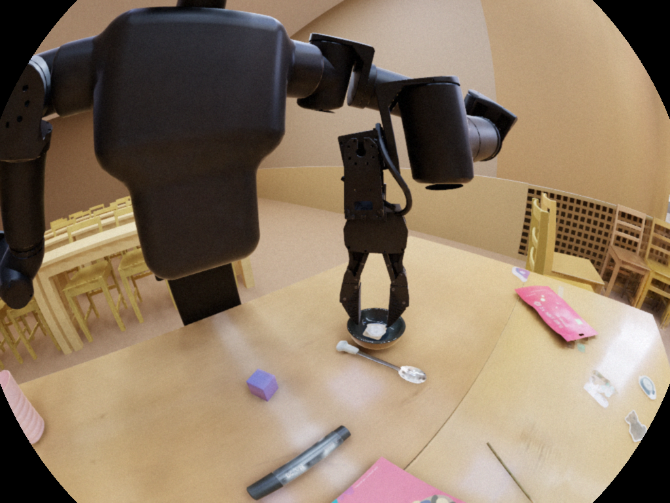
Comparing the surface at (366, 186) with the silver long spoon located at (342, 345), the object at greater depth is the silver long spoon located at (342, 345).
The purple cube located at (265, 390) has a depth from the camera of 27.3 centimeters.
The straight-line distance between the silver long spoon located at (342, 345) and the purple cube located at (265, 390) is 14.4 centimeters.
